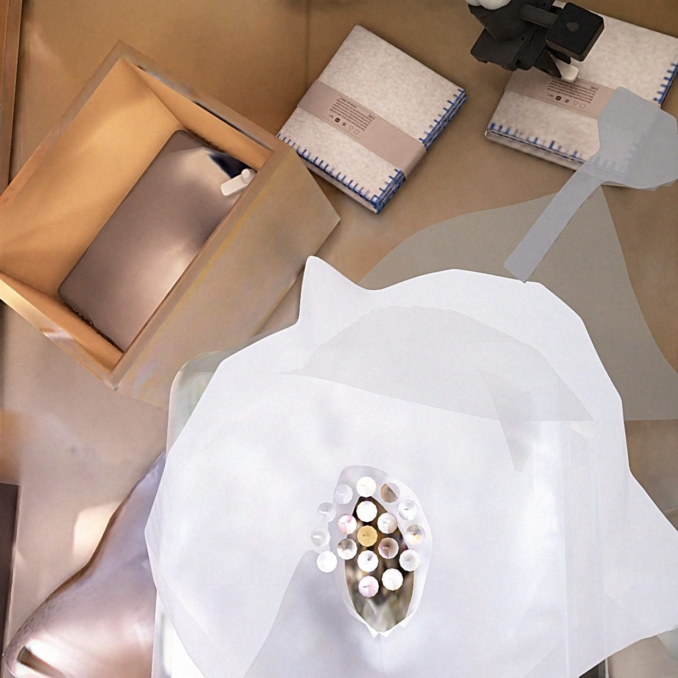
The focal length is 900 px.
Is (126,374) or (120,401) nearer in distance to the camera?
(126,374)

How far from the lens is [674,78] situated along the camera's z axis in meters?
1.03

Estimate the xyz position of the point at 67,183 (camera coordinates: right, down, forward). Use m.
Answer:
(-0.309, -0.177, 1.020)

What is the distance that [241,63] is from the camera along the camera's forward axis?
3.849 ft

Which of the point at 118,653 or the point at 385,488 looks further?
the point at 118,653

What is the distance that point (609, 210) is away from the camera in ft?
3.32

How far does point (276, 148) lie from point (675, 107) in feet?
1.53

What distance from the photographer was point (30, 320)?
36.45 inches

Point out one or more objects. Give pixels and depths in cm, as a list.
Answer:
- folded white cloth (375, 96): 108.1 cm
- small white knobbed bar (231, 186): 105.5 cm

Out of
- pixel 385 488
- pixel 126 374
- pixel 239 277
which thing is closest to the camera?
pixel 385 488

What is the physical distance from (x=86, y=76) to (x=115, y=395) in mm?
452

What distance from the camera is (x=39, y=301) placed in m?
0.99

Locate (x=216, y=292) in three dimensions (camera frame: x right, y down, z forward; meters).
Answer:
(-0.129, -0.049, 0.941)

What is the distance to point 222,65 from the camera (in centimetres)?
118.0

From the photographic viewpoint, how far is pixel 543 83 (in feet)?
3.39

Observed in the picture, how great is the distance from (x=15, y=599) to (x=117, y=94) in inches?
23.93

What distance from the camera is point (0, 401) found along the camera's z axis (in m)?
1.14

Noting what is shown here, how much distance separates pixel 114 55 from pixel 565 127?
20.00 inches
